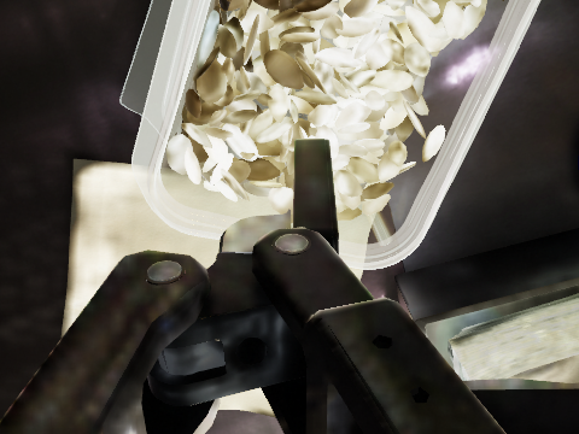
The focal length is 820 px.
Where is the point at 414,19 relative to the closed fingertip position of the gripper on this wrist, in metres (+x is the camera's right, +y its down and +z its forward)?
(0.020, -0.076, 0.190)

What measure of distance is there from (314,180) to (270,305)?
0.033 meters

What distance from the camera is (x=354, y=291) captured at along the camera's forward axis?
0.362 feet

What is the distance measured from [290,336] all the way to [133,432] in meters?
0.030

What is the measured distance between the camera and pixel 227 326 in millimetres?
117

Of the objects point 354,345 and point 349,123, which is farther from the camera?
point 349,123

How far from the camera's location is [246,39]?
36.4 centimetres

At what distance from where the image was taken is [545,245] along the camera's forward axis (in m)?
0.484

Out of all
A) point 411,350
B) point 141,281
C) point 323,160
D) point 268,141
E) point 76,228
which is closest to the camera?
point 411,350

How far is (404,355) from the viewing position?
9.3 centimetres

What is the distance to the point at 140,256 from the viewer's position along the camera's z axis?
4.72 inches

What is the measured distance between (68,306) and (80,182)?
3.21 inches

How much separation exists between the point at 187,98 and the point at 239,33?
0.037 meters

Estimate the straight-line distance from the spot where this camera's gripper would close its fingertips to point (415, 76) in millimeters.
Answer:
227

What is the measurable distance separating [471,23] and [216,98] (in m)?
0.116

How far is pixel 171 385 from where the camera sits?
0.392ft

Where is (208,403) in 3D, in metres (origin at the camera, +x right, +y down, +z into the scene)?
(-0.013, 0.029, 0.126)

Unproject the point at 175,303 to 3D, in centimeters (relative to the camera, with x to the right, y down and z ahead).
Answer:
(-1.5, 1.2, 11.1)

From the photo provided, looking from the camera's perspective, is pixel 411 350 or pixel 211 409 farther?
pixel 211 409

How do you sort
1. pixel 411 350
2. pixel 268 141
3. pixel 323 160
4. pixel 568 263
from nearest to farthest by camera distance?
pixel 411 350 < pixel 323 160 < pixel 268 141 < pixel 568 263

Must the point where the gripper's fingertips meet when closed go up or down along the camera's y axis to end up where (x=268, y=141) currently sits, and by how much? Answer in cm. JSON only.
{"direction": "up", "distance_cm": 2.4}

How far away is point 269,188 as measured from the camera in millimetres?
389

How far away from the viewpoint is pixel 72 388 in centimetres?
9.6

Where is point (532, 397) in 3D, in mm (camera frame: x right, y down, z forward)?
(29, 21, 97)

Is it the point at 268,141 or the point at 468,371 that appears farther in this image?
the point at 468,371

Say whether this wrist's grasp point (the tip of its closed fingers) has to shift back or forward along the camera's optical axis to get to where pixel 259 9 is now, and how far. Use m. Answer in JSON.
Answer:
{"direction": "forward", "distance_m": 0.193}
